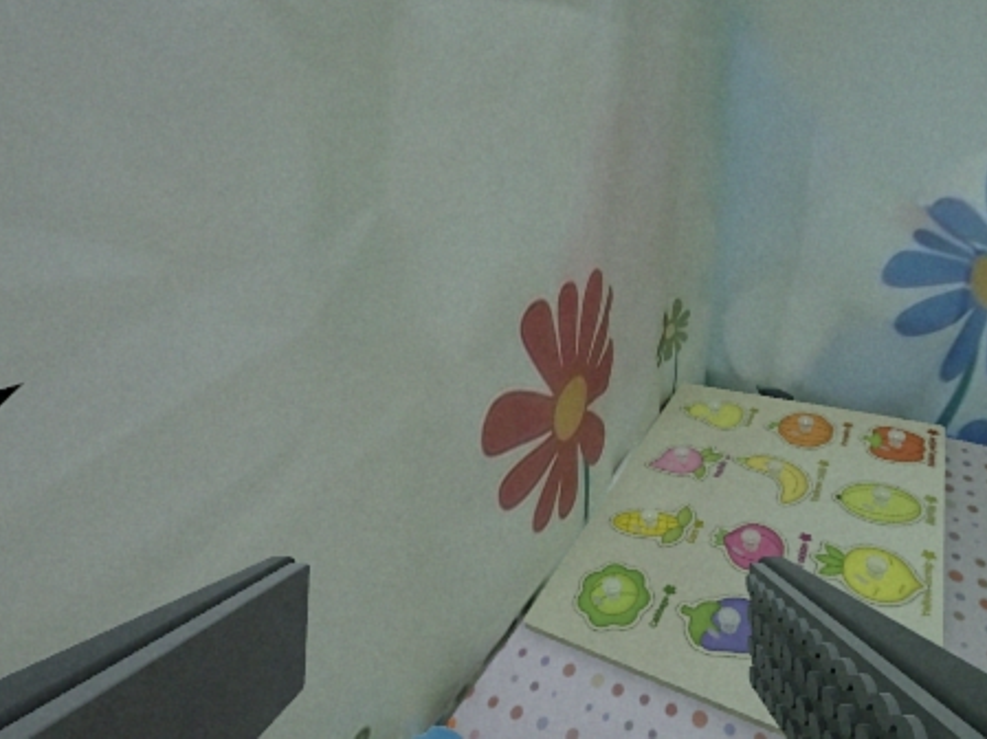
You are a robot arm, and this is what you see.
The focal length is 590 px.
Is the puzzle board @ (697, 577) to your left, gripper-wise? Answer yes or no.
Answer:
No.
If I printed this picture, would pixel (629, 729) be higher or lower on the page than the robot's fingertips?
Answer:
Lower.
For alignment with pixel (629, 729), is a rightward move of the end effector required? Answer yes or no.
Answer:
Yes.
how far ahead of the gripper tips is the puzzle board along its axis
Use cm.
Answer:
~28.2 centimeters.
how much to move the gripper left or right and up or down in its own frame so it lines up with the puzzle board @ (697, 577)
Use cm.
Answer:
9.4 centimeters right / 7.4 centimeters down.
